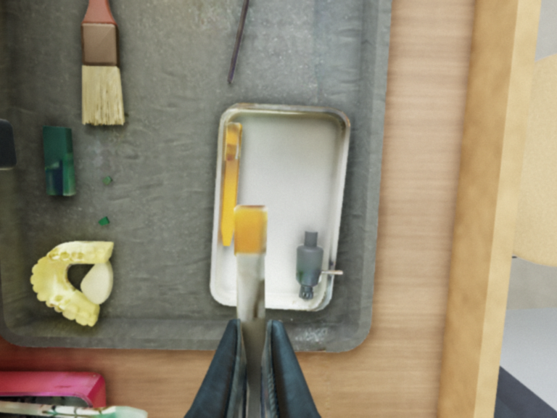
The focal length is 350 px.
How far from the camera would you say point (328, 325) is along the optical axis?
0.288 metres

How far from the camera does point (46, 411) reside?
23.7 centimetres

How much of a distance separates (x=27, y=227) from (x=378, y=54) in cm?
29.1

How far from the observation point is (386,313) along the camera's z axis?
295 mm

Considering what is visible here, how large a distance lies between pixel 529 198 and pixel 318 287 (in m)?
0.465

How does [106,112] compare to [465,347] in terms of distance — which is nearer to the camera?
[106,112]

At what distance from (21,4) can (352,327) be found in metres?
0.343

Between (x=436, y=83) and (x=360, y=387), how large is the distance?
0.253 metres

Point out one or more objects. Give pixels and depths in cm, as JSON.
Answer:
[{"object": "pink tool tray", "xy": [22, 384], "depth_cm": 25.5}, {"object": "yellow dental cast", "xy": [85, 308], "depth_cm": 26.0}, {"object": "dark grey cylinder", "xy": [309, 263], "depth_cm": 25.7}, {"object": "brush", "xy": [102, 99], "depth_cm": 24.5}, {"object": "utility knife", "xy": [231, 165], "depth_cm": 25.5}]

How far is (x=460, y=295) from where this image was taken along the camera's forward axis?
281 mm

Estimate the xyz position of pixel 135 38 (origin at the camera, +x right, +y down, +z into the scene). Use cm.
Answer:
(-10.4, -12.4, 24.9)

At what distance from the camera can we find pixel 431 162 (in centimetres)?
28.3

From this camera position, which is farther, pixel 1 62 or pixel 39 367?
pixel 39 367

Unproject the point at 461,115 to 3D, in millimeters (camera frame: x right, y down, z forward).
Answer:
(140, -72, 280)

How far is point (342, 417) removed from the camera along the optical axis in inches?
11.98

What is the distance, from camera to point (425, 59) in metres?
0.272

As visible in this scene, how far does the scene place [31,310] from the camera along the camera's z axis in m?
0.267
